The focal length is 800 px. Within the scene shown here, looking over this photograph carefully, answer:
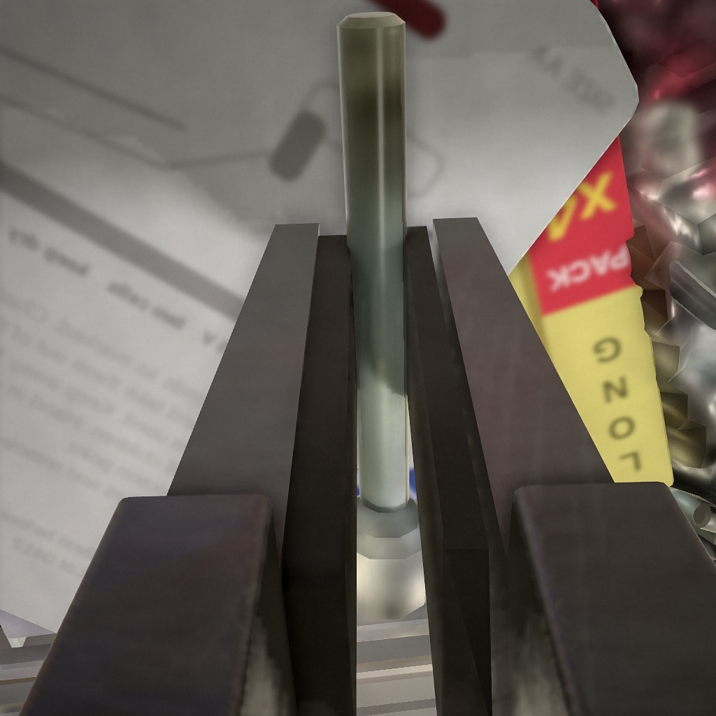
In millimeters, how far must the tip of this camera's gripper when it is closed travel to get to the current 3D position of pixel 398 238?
10

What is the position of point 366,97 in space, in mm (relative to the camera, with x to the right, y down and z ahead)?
(1, -20, 62)

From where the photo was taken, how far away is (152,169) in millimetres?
93

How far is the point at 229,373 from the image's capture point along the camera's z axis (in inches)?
2.05

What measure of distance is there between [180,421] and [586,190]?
0.061 meters

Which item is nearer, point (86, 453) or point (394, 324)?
point (394, 324)

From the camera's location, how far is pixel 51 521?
11.5cm

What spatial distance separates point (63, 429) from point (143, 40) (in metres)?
0.052

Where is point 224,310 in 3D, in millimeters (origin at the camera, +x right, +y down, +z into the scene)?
(-17, -6, 102)

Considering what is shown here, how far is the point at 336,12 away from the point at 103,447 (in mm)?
64

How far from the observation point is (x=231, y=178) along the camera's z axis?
0.310 feet

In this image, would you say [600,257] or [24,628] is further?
[24,628]

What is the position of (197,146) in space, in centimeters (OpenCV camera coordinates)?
(-1.9, -2.5, 9.3)

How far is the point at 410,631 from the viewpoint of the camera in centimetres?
13.0

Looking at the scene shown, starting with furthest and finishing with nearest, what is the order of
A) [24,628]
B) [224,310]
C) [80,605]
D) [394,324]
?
1. [24,628]
2. [224,310]
3. [394,324]
4. [80,605]

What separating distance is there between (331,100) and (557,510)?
6.9cm

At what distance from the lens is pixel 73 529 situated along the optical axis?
0.115 m

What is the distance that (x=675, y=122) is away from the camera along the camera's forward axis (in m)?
0.104

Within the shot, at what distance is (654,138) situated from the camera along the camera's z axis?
10.5cm

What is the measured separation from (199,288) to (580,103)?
5.1 centimetres

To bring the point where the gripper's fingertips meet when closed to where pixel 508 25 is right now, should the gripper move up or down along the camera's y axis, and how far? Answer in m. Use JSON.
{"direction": "up", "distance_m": 0.031}

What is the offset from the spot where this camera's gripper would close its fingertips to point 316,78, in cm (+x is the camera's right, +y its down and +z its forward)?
(-0.7, -2.6, 1.3)

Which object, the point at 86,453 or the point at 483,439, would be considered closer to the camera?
the point at 483,439

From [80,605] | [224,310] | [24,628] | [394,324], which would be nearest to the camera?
[80,605]

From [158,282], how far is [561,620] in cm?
8.0

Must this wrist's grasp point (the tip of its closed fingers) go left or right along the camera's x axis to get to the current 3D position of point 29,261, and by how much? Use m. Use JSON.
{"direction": "left", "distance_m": 0.042}

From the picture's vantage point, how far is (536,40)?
89 millimetres
